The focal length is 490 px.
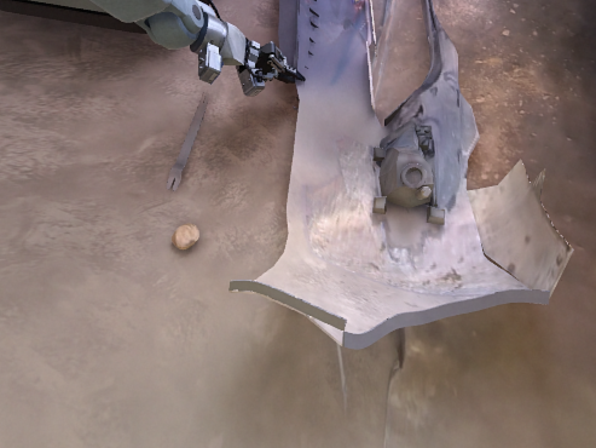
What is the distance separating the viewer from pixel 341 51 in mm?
1110

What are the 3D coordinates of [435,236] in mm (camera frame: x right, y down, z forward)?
(267, 25, 958)

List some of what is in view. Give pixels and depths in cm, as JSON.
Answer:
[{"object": "long grey panel", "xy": [393, 229], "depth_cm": 96.7}]

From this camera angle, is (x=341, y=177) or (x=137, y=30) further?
(x=137, y=30)

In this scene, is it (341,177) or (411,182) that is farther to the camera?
(341,177)

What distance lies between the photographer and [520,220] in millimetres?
919

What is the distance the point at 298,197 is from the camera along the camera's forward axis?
0.970 m

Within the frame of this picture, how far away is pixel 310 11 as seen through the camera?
1113 millimetres

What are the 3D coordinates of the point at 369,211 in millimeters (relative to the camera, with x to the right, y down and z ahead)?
(142, -25, 983)

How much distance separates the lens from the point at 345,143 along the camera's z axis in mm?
1039

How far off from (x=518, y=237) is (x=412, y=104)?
343 mm

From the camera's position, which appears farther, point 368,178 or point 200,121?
point 200,121

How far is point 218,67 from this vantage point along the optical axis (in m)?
0.890

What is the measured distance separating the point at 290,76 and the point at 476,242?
0.505 m

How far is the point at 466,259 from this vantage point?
939 millimetres

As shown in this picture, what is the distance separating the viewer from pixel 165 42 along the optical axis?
34.46 inches

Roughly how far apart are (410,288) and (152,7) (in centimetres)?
63.6

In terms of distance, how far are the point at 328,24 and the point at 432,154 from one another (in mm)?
393
